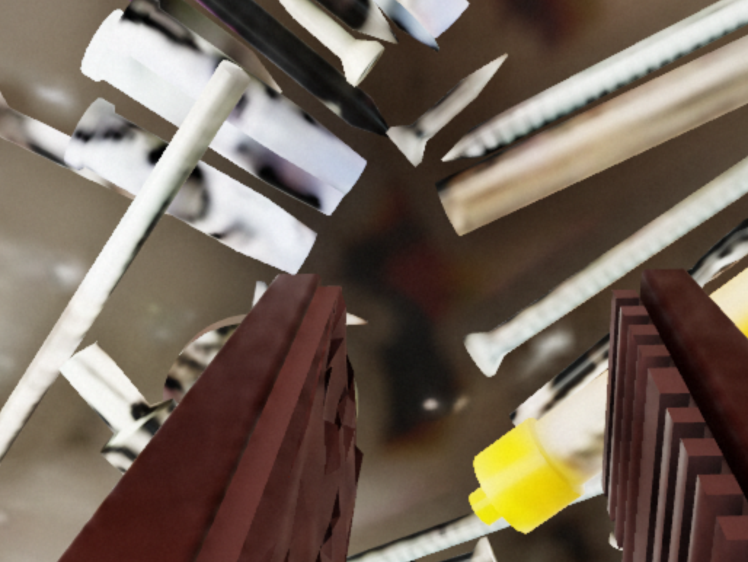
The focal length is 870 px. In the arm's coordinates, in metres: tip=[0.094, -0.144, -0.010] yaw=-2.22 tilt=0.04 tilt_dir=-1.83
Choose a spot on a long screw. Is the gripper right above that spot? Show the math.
Long screw: at (620, 259)
Going straight down, the gripper lands at: (462, 234)
Gap right in the image ≈ 0.024 m
Gap up in the image ≈ -0.003 m
Image right, in the arm's axes = (cos(yaw), sin(yaw)) = (cos(-2.22), sin(-2.22)) = (-0.605, -0.797)
Image up, in the arm's axes = (-sin(yaw), cos(yaw)) = (0.797, -0.605)
Move = gap right · image right + gap up · image up = 0.024 · (-0.605, -0.797) + (-0.003) · (0.797, -0.605) = (-0.017, -0.017) m
Target = tip + move = (0.094, -0.144) + (-0.017, -0.017) = (0.077, -0.161) m
Distance to move = √((-0.017)² + (-0.017)²) = 0.024 m
Lined up (within 0.02 m)? 0.024 ≥ 0.02, so no
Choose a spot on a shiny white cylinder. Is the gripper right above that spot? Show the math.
Shiny white cylinder: at (173, 98)
Going straight down, the gripper lands at: (462, 234)
Gap right in the image ≈ -0.038 m
Gap up in the image ≈ 0.022 m
Image right, in the arm's axes = (cos(yaw), sin(yaw)) = (cos(-2.22), sin(-2.22)) = (-0.605, -0.797)
Image up, in the arm's axes = (-sin(yaw), cos(yaw)) = (0.797, -0.605)
Move = gap right · image right + gap up · image up = -0.038 · (-0.605, -0.797) + 0.022 · (0.797, -0.605) = (0.041, 0.017) m
Target = tip + move = (0.094, -0.144) + (0.041, 0.017) = (0.135, -0.127) m
Distance to move = √(0.041² + 0.017²) = 0.044 m
Lined up (within 0.02 m)? 0.044 ≥ 0.02, so no
